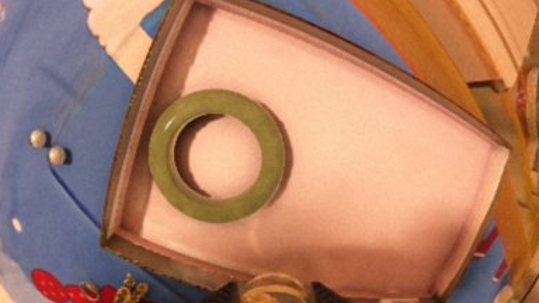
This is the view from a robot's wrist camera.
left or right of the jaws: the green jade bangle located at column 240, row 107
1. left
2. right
1
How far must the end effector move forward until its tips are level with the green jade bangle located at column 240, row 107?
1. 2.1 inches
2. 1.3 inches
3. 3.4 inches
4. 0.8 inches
2
